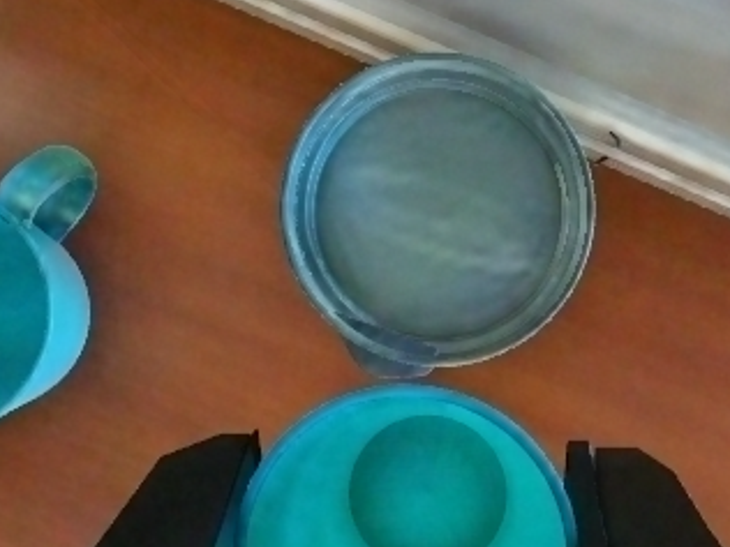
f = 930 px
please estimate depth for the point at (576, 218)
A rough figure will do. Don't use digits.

Nineteen centimetres

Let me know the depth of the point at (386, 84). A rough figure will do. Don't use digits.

Twenty centimetres

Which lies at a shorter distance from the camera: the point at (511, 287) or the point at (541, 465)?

The point at (541, 465)

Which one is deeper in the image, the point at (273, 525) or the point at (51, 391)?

The point at (51, 391)

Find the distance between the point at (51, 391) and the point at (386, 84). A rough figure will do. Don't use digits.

Thirteen centimetres

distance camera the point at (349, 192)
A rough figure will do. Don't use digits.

Twenty centimetres

